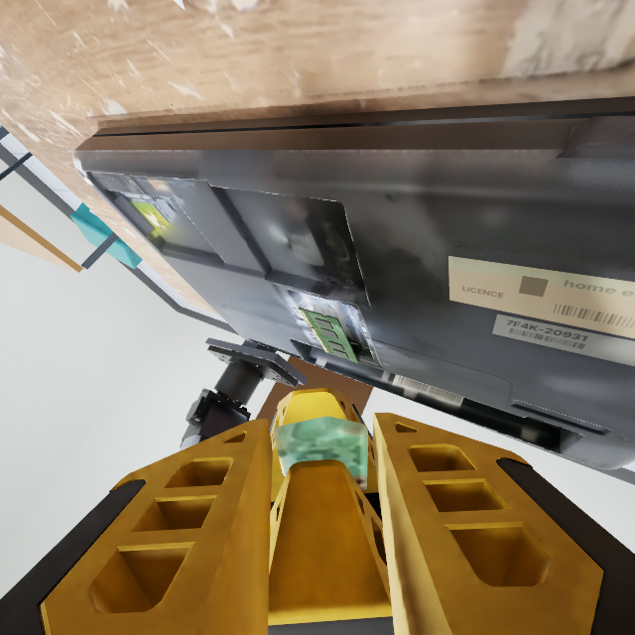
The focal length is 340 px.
Q1. Say which is nearer to the lens: pixel (382, 478) or the wooden-top table near (22, 236).
A1. Pixel (382, 478).

Q2. Need depth of the green ram module near (336, 340) from the camera.
A2. 9.6 inches.

Q3. quick q: pixel (367, 512) farther from cam than pixel (565, 320)?
A3. No.

